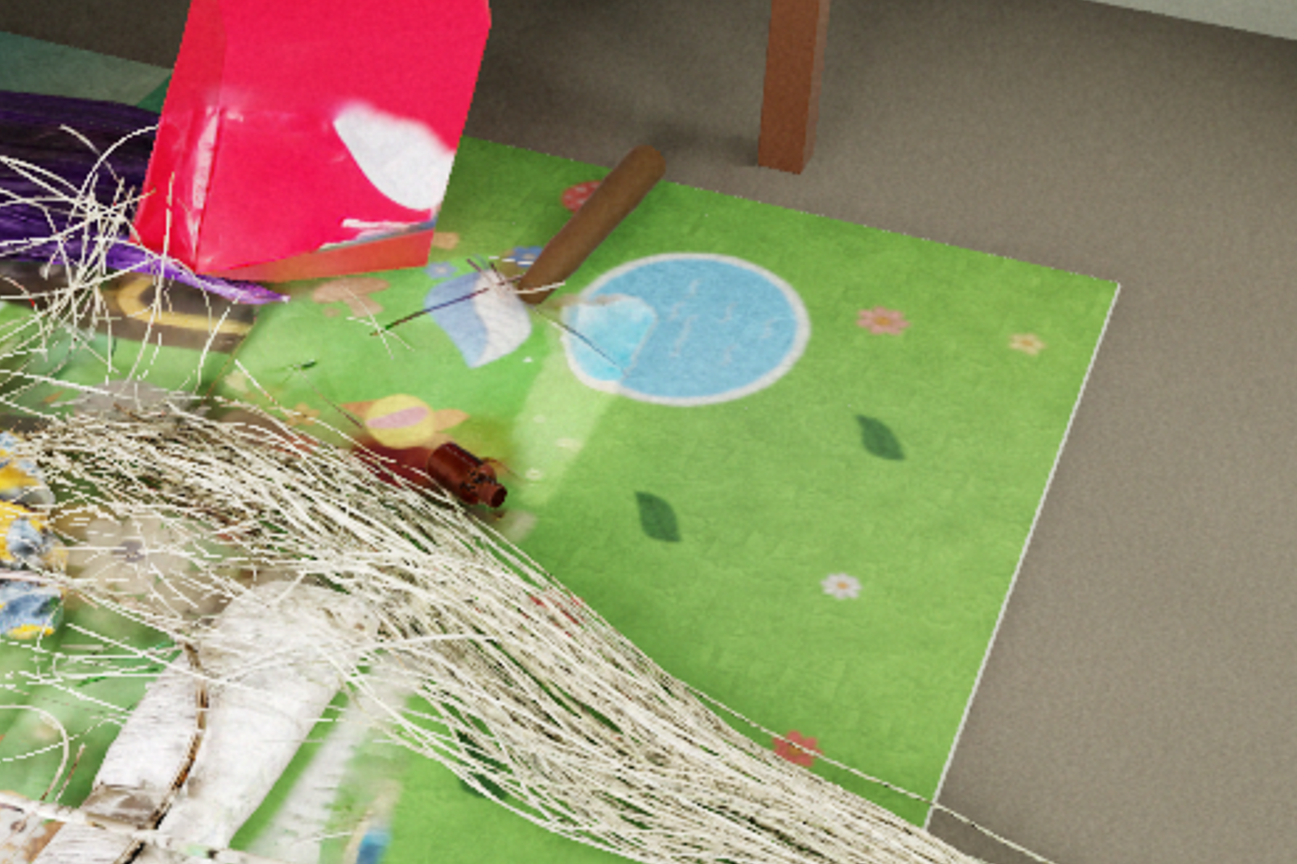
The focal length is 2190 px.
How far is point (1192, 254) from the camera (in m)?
2.685
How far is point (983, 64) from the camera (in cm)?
308.4
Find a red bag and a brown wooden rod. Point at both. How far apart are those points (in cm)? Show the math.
Red bag: at (360, 91), depth: about 236.4 cm
Brown wooden rod: at (614, 212), depth: about 261.4 cm
Difference across the image: about 29.2 cm
Depth difference = 261.4 - 236.4 = 25.0 cm
Straight-line distance = sqrt(difference across the image^2 + depth difference^2) = sqrt(29.2^2 + 25.0^2) = 38.4 cm
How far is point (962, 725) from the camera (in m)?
1.978
